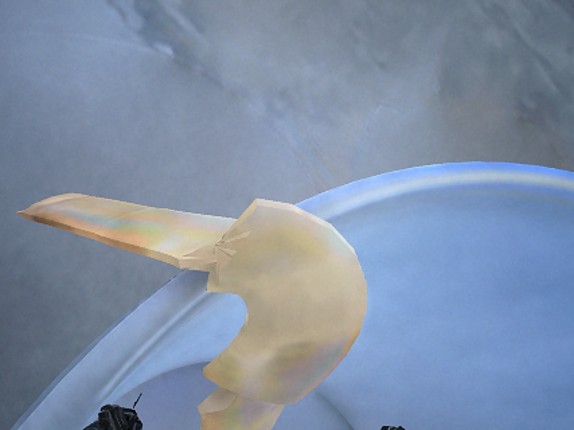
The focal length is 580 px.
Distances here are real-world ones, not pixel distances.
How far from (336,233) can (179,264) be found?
0.094ft

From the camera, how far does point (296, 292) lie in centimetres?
10.7

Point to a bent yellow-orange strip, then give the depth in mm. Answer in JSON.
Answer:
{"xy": [282, 276], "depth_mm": 103}

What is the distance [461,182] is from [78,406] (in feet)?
0.35

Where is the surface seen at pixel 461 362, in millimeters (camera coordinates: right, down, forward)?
(94, 79, 314)

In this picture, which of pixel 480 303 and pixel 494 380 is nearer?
pixel 480 303

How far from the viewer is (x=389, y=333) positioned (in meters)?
0.32

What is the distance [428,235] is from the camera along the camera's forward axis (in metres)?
0.19

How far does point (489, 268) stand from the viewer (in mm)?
223

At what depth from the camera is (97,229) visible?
0.14 m

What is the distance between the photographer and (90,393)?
0.347 feet

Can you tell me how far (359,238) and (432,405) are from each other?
0.769ft

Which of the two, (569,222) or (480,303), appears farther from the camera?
(480,303)

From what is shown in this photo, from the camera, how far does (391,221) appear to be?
6.53 inches

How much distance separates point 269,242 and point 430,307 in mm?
193

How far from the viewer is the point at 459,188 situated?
0.512 ft

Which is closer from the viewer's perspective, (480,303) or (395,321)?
(480,303)

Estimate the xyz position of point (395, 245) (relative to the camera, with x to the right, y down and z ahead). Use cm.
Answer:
(3.7, 1.0, 19.8)
